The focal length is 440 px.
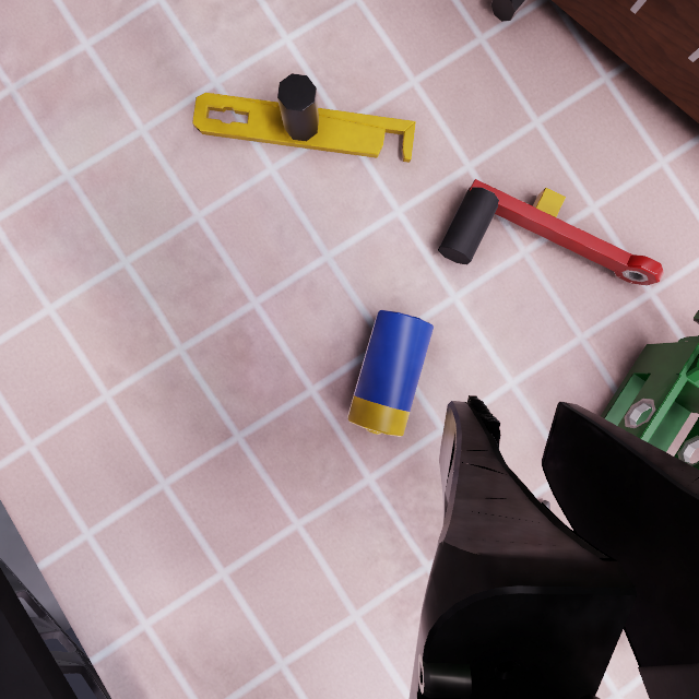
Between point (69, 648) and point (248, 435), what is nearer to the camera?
point (248, 435)

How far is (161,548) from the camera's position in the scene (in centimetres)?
19.7

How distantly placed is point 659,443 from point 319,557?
6.35 inches

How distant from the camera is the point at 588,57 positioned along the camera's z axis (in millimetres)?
210

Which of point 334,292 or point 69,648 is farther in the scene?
point 69,648

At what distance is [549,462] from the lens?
12.1cm

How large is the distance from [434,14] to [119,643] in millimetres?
321

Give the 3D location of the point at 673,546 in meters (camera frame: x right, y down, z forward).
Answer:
(0.057, 0.035, 0.078)

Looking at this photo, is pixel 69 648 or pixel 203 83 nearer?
pixel 203 83

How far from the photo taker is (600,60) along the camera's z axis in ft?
0.689

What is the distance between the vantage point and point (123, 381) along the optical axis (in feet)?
0.654

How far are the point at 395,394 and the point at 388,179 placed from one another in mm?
101

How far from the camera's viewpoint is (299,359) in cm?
20.1

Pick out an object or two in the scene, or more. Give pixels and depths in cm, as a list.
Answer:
- lever (588, 247): 19.3 cm
- flat yellow bar (326, 128): 20.1 cm

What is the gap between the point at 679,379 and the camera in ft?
0.569

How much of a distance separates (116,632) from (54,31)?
27.4 cm

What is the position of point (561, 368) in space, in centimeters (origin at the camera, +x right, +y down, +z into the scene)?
(9.8, 0.9, 20.5)

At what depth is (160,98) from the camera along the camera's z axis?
0.204 m
